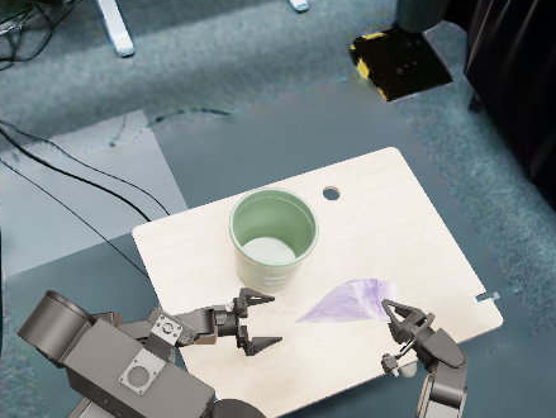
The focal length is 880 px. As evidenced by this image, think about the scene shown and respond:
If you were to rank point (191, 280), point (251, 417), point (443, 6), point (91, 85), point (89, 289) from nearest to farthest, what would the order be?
point (251, 417), point (191, 280), point (89, 289), point (91, 85), point (443, 6)

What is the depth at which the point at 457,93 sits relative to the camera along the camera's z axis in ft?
11.511

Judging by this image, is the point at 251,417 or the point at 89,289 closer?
the point at 251,417

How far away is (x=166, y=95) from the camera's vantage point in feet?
10.956

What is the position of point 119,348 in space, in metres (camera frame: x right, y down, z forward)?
(-0.292, 0.258, 1.627)

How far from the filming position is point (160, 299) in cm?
218.2

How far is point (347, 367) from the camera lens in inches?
84.23

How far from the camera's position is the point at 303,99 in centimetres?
340.3

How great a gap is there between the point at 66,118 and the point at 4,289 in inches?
28.27

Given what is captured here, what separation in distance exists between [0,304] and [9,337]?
0.376 ft

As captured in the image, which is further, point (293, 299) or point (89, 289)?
point (89, 289)

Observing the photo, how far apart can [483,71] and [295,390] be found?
70.86 inches

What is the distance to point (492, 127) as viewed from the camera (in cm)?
343.2

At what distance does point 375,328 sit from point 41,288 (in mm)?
1205

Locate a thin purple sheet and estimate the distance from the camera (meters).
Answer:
[355,299], 1.990 meters

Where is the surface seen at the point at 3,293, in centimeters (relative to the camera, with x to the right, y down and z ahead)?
(-88.5, 27.1, 283.2)

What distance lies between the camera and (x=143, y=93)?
10.938 feet

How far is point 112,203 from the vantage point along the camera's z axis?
305.6cm

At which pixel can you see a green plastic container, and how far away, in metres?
[262,247], 2.288 metres
